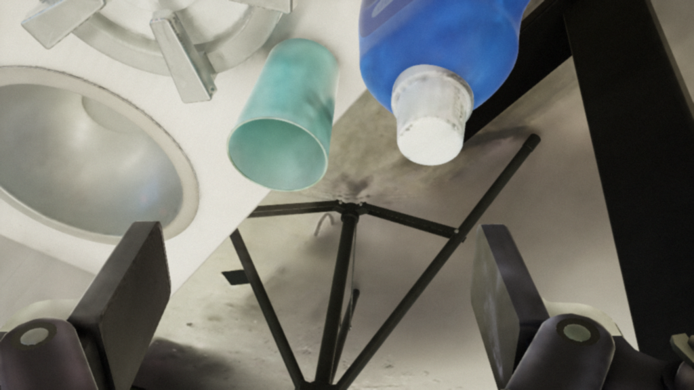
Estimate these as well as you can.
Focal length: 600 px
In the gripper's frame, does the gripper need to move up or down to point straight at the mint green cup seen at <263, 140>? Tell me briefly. Go down.
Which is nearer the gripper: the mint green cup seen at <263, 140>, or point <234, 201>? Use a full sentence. The fingertips lie closer to one of the mint green cup and point <234, 201>: the mint green cup.
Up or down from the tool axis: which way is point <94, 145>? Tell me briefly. You'd move down.
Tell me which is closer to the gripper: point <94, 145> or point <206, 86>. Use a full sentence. Considering point <94, 145> and point <206, 86>, the one nearest the gripper tips turns out to be point <206, 86>.
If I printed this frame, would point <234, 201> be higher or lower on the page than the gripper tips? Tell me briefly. Point <234, 201> is higher in the frame.
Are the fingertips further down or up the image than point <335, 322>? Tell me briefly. In the image, the fingertips appear further up.
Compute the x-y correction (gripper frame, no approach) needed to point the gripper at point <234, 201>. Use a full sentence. Move the gripper 2.8 inches to the left and 4.3 inches down.
